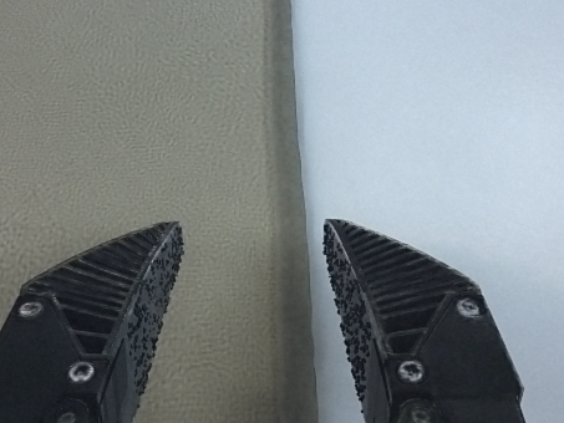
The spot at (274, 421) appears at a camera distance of 20.1 cm.
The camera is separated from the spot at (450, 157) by 26.3 cm.
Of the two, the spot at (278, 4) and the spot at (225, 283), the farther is the spot at (278, 4).
